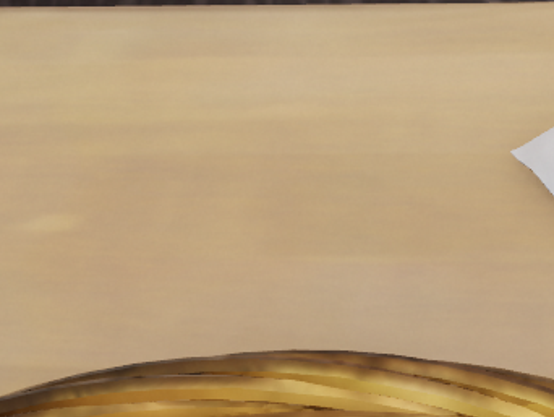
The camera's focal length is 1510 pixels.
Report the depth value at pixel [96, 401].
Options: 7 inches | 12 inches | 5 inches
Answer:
7 inches
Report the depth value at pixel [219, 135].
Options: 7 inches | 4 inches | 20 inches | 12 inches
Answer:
12 inches
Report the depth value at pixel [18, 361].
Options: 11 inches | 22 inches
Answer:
11 inches
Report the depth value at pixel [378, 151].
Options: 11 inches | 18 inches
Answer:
11 inches
